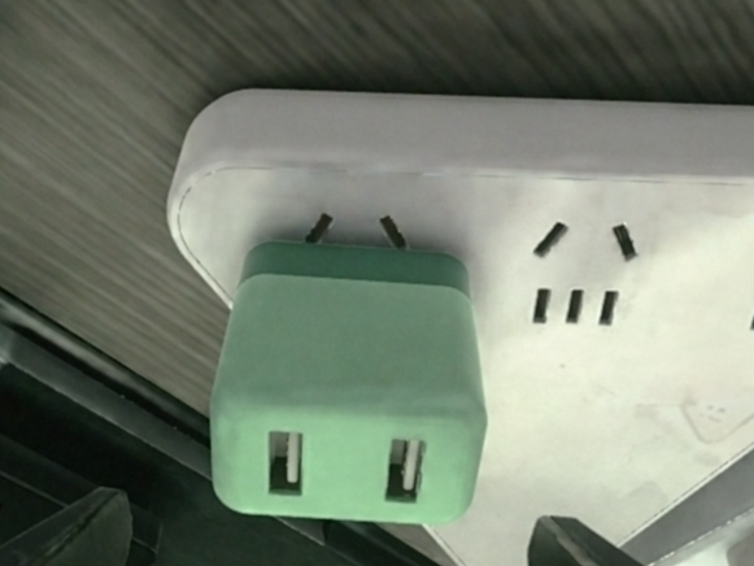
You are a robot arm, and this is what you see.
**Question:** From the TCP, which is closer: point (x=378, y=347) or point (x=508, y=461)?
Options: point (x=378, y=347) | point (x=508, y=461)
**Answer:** point (x=378, y=347)

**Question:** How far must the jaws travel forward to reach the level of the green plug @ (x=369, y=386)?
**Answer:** 0.7 centimeters

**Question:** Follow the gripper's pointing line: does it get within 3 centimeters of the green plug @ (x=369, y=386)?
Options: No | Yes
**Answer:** Yes

